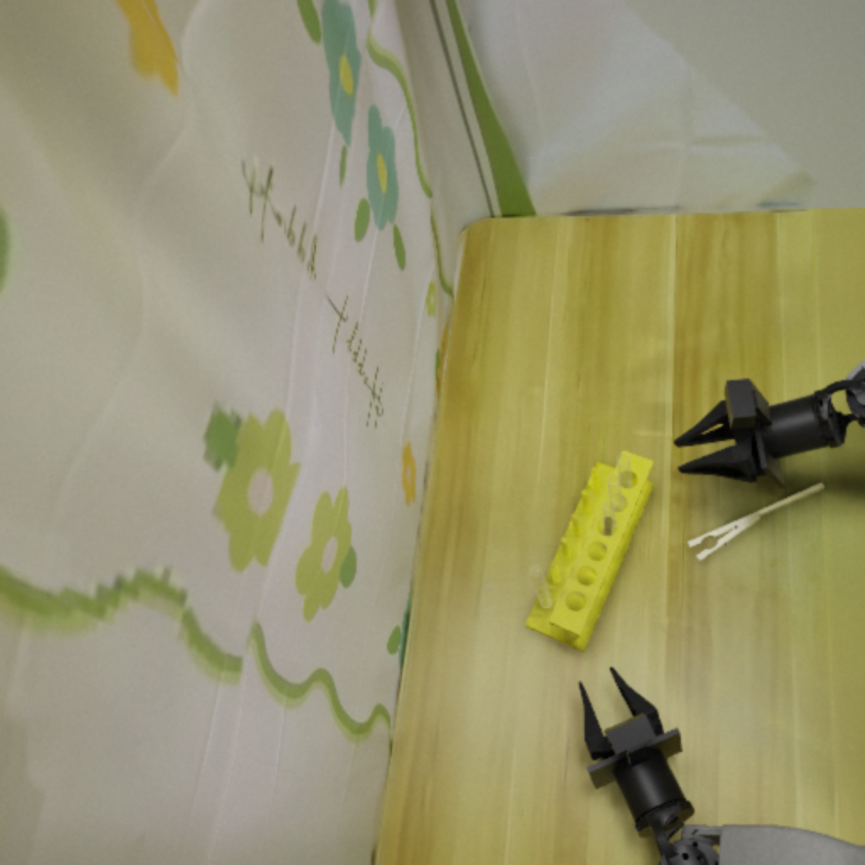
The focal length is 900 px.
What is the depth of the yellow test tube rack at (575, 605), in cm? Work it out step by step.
Actual size: about 7.9 cm
Edge pixels: (564, 534), (623, 558)
Size in the image = sqrt((623 - 564)^2 + (558 - 534)^2) = 64 px
Distance = focal length * actual size / size in the image = 900 * 7.9 / 64 = 111.1 cm
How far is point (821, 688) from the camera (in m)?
1.021
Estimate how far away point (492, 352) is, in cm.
128.3
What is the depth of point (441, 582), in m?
1.159
